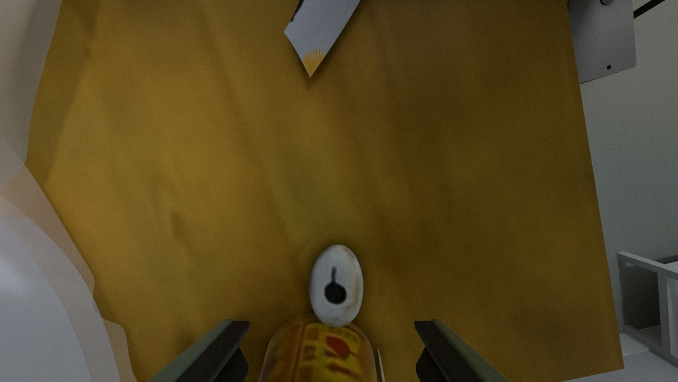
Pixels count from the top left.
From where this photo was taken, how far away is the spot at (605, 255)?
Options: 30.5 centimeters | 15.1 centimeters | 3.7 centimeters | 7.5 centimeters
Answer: 15.1 centimeters
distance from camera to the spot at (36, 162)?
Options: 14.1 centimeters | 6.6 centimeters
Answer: 14.1 centimeters
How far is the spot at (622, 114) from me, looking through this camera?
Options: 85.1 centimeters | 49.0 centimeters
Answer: 85.1 centimeters
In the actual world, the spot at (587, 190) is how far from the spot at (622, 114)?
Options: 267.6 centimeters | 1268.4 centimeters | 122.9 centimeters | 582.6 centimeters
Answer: 122.9 centimeters
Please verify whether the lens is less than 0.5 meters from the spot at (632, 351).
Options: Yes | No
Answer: No
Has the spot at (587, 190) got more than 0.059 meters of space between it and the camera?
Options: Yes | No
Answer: Yes
